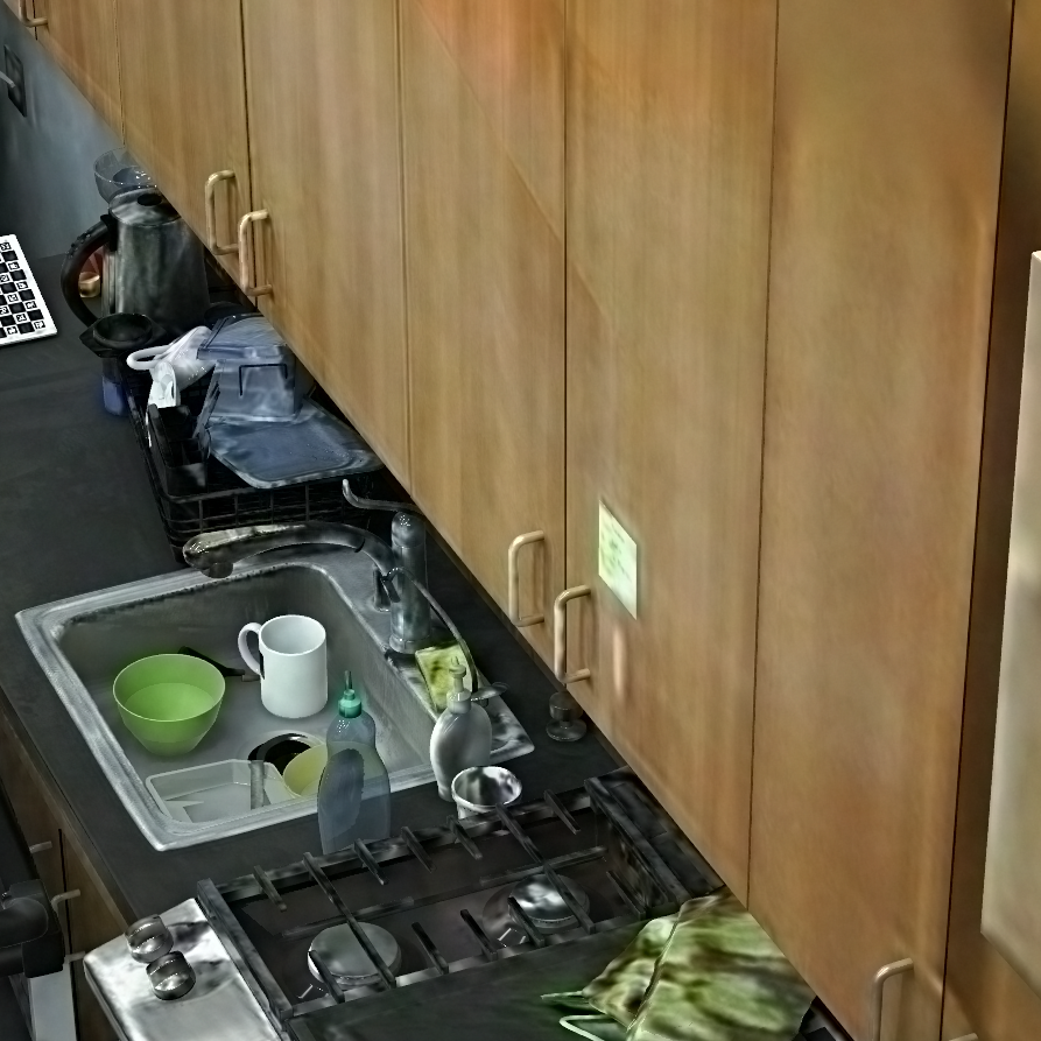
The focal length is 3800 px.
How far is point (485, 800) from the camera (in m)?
4.37
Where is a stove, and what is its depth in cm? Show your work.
Position in the image: (379, 849)
Edges: (240, 956), (642, 833)
Size in pixels = √((642 - 240)² + (956 - 833)²) = 420 px
True size ≈ 48.1 cm
Depth = focal length × true size / size in pixels = 3800 × 48.1 / 420 = 435.2 cm
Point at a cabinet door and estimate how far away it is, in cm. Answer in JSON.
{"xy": [667, 464], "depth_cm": 337.0}
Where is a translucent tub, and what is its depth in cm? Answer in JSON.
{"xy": [217, 778], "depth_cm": 467.7}
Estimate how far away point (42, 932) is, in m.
4.17
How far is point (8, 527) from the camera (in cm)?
495.0
